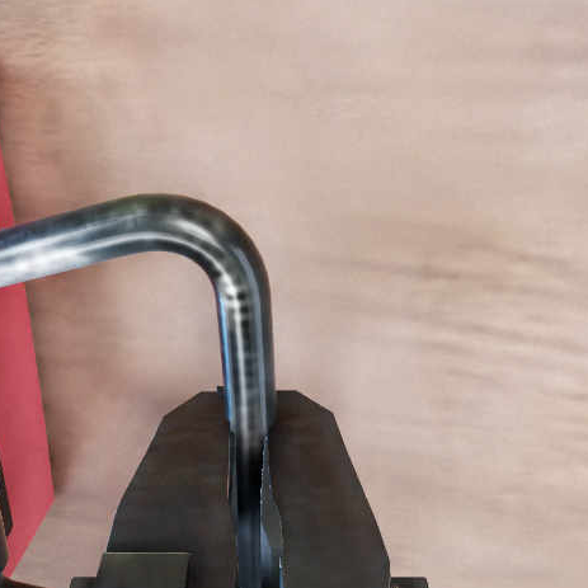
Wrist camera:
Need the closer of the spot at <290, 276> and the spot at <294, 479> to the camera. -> I'd say the spot at <294, 479>.
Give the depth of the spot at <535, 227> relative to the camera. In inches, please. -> Approximately 5.2 in.
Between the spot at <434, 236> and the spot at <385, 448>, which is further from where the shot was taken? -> I'd go with the spot at <385, 448>.
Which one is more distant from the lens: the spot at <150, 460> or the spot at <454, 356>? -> The spot at <454, 356> is farther.
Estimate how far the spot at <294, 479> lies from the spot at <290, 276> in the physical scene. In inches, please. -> roughly 2.0 in
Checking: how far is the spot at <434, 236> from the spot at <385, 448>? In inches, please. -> The distance is about 2.1 in.
